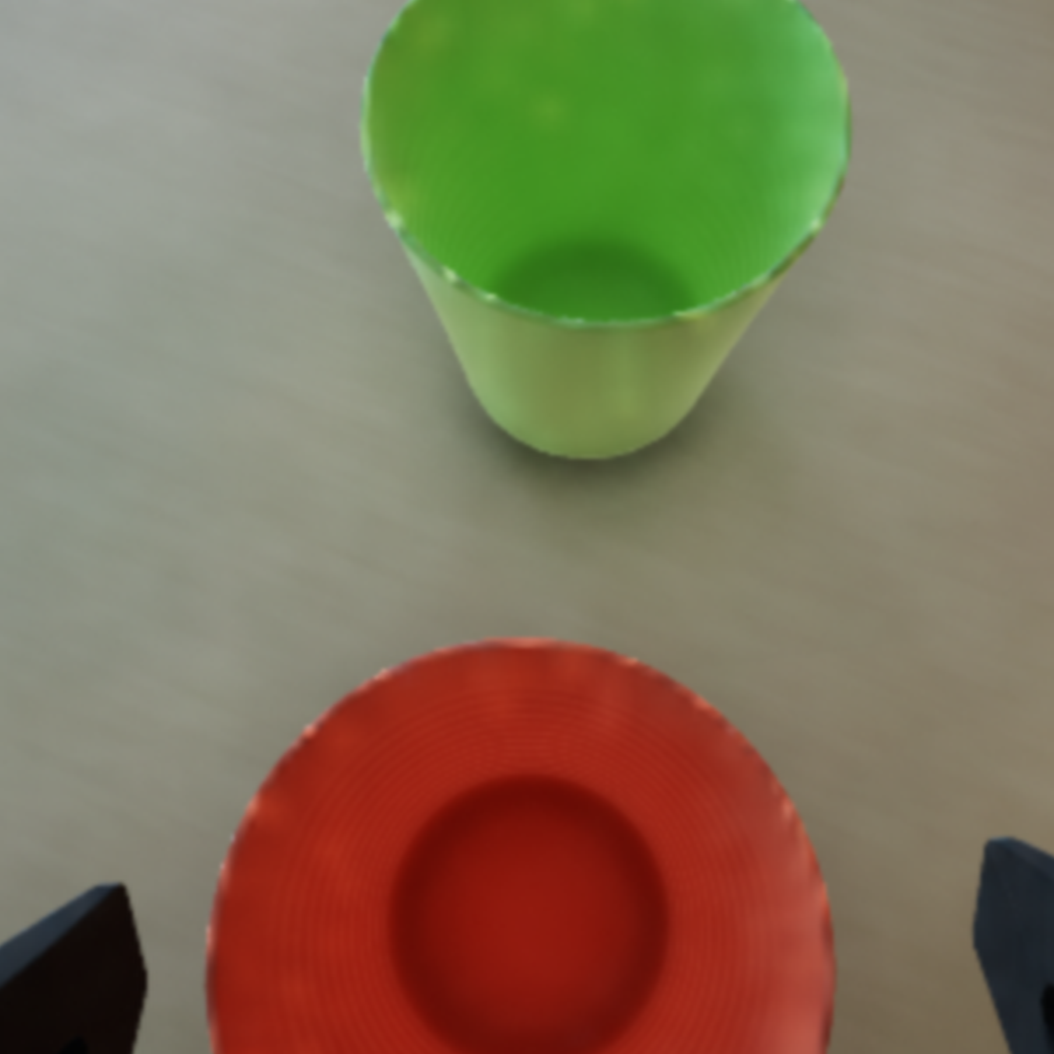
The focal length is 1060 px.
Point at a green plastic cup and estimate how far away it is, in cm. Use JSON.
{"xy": [562, 82], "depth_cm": 20.7}
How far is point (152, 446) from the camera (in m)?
0.24
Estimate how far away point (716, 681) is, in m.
0.23
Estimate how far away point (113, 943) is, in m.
0.11
